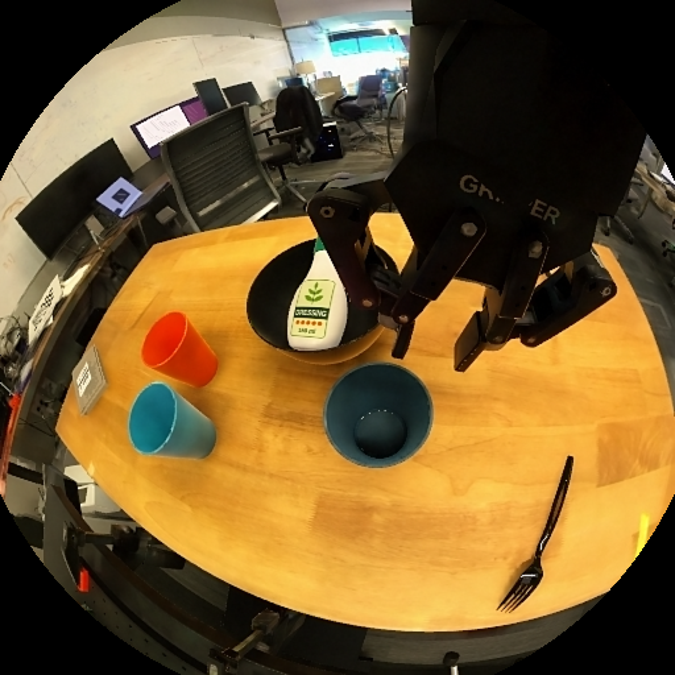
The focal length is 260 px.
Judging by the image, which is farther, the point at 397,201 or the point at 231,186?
the point at 231,186

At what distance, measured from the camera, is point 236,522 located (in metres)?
0.206

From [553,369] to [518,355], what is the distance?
52mm

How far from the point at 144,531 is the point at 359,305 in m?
0.411

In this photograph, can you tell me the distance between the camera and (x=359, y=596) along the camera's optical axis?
0.150 m

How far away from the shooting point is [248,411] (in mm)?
276

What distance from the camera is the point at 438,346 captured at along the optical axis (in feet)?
0.912

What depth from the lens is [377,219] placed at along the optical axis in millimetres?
430

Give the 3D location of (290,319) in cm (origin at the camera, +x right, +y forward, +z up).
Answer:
(-4.9, 26.2, 1.8)

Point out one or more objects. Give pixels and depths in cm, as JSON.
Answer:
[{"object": "black office chair", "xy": [297, 129], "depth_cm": 140.5}, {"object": "laptop", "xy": [120, 190], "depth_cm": 97.0}, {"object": "dark blue cup", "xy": [364, 429], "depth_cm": 24.1}, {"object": "orange cup", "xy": [187, 357], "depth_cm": 25.3}, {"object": "light blue cup", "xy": [160, 422], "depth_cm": 23.8}]

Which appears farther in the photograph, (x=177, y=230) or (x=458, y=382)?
(x=177, y=230)

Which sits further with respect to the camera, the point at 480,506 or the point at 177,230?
the point at 177,230

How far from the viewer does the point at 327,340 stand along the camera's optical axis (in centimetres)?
24.8

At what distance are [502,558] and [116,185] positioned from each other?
2048 mm

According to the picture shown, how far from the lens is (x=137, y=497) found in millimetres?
226

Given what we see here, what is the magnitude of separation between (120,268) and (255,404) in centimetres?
157.7

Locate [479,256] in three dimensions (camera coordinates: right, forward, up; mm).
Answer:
(52, 81, 30)

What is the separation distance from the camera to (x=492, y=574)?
0.441 ft
